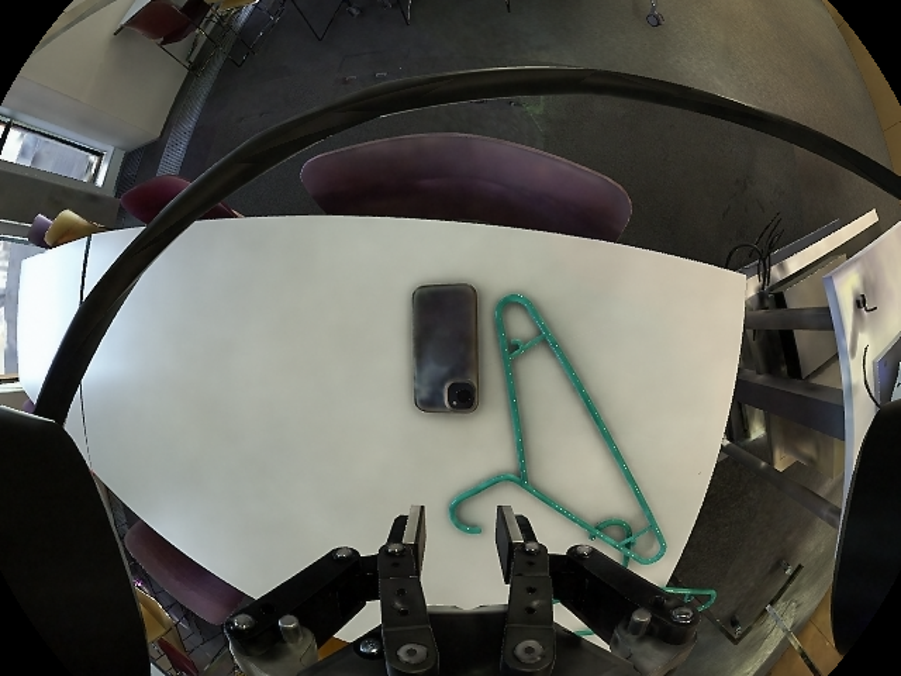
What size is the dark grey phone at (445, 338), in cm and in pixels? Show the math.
Physical size ≈ 15.2 cm
Edge pixels: (445, 284), (445, 412)
Apparent size = 412 − 284 = 128 px
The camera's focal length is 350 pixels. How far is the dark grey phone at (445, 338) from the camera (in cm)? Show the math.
Distance = focal length × physical size / apparent size = 350 × 15.2 / 128 = 41.6 cm
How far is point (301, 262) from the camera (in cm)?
45.4
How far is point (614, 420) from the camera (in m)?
0.38
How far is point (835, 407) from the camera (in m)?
0.36
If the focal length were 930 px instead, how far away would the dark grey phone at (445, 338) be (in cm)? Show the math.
Distance = focal length × physical size / apparent size = 930 × 15.2 / 128 = 110.4 cm
